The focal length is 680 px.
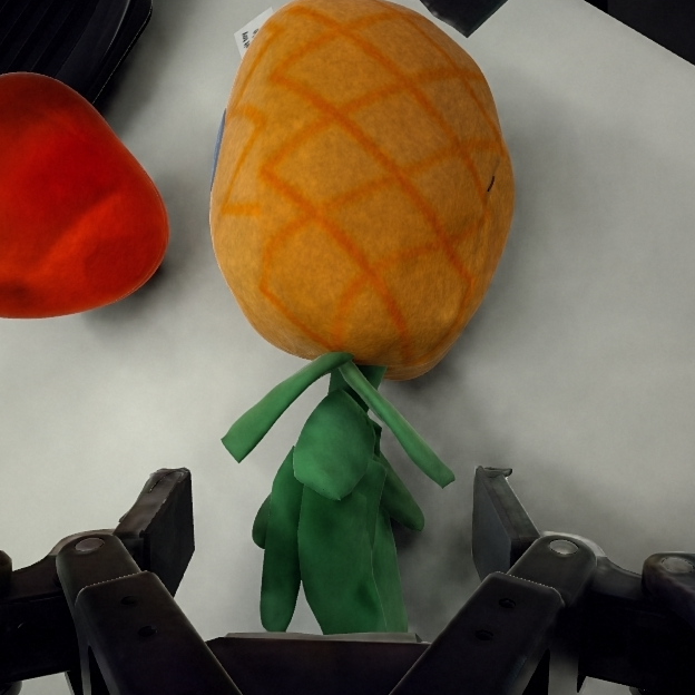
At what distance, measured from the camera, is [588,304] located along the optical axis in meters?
0.195

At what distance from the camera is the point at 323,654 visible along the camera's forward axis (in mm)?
97

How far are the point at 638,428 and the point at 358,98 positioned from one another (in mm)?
111

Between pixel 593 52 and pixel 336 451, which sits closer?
pixel 336 451

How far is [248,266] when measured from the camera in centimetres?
16.3

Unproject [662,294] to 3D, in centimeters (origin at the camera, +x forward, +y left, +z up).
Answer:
(18.9, -8.8, 1.5)

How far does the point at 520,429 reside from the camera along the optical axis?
0.190 m

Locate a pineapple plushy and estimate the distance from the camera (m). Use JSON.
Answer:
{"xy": [332, 227], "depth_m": 0.149}

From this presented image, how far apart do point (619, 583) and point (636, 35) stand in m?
0.180

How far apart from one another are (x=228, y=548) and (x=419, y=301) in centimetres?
10.4

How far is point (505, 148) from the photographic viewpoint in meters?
0.180

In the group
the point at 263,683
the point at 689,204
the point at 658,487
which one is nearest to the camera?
the point at 263,683

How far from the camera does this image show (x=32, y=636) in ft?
0.359

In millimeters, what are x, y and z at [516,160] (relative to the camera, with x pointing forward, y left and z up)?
(220, -55, 61)

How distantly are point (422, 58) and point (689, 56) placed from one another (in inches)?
43.40

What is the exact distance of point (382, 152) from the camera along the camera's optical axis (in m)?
0.151

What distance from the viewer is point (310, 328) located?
0.158m
